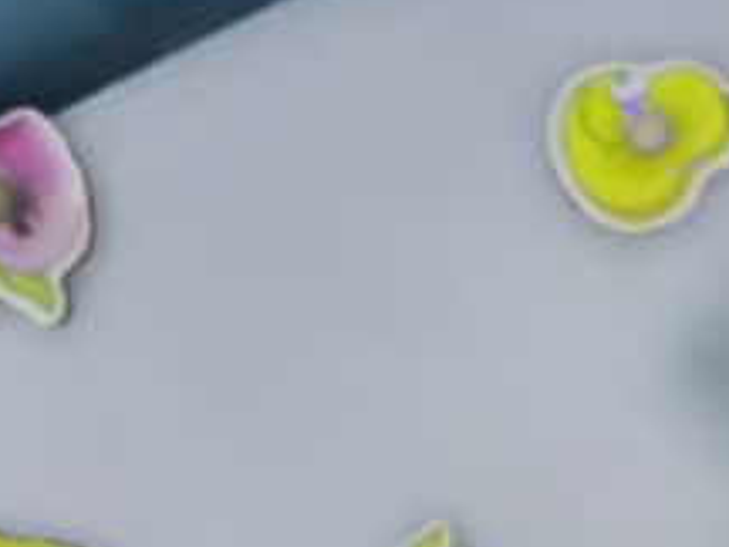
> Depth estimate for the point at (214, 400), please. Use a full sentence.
The camera is separated from the point at (214, 400) by 8.4 in.
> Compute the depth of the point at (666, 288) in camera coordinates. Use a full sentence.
The camera is separated from the point at (666, 288) by 8.0 in.
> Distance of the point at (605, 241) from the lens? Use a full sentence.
The z-distance from the camera to the point at (605, 241) is 8.2 in.
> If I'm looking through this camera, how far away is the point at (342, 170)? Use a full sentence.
The camera sees the point at (342, 170) at a depth of 8.7 in.
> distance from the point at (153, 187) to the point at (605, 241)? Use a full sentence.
From the point at (153, 187) to the point at (605, 241) it is 5.0 in.
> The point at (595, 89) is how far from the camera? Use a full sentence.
The z-distance from the camera to the point at (595, 89) is 8.4 in.
